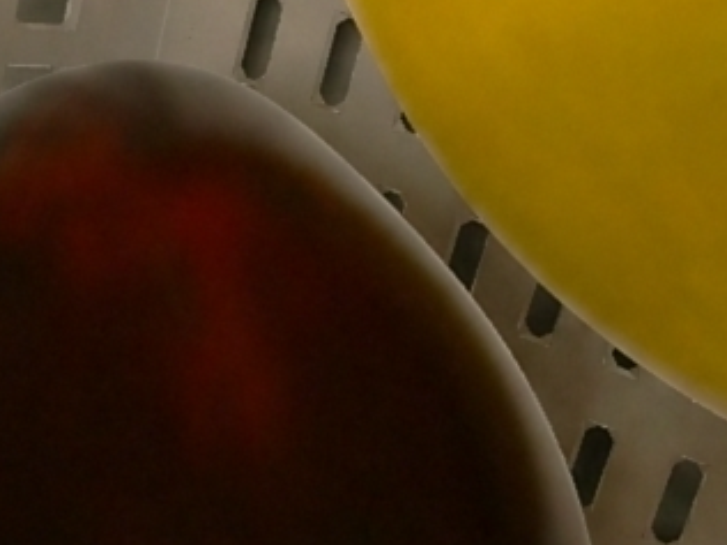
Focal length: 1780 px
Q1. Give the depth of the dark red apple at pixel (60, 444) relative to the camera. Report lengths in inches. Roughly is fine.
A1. 5 inches.

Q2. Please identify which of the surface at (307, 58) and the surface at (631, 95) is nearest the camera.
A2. The surface at (631, 95).

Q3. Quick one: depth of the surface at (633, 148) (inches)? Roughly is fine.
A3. 5 inches.

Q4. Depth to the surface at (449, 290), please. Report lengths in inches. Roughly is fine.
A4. 6 inches.

